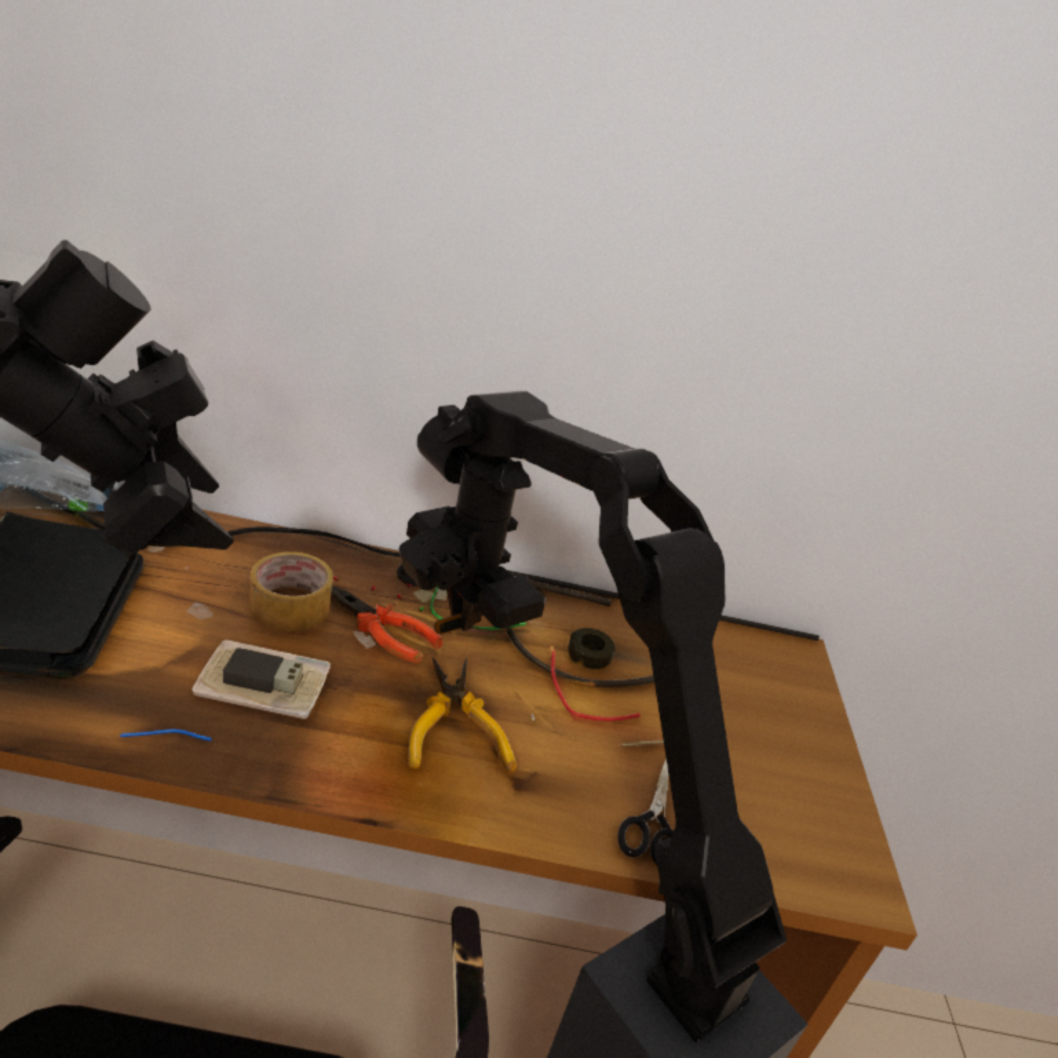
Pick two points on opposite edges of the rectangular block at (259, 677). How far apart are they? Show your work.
Real size ≈ 12.7 cm
Edges: (205, 666), (320, 691)
Size in the image = √((320 - 205)² + (691 - 666)²) = 118 px
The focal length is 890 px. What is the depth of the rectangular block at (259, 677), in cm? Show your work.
Distance from the camera = focal length × real size / size in the image = 890 × 12.7 / 118 = 95.8 cm
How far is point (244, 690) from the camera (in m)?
0.939
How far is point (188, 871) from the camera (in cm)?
156.8
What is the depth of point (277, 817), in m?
0.841
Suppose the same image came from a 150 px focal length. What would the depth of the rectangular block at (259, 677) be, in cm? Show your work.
Distance from the camera = focal length × real size / size in the image = 150 × 12.7 / 118 = 16.1 cm
